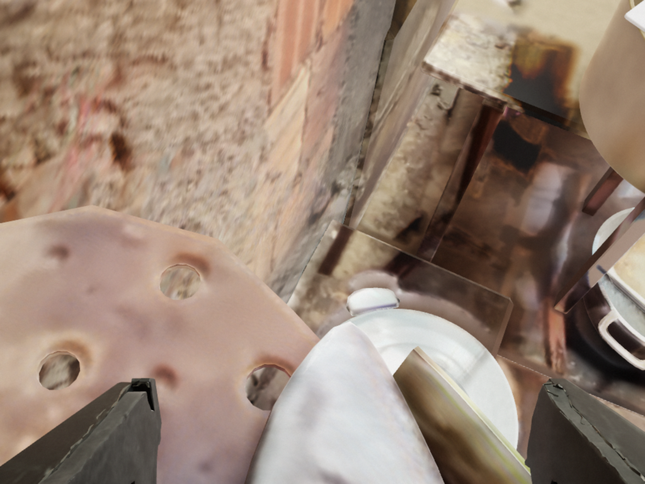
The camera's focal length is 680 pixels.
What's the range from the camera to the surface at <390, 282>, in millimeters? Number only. 1290
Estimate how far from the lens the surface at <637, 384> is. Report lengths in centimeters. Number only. 160.8
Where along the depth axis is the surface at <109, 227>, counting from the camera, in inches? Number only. 6.0
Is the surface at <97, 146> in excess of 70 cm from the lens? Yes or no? No
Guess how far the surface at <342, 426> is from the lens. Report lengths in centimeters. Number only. 10.3
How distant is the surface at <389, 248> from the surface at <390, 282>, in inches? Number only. 2.9
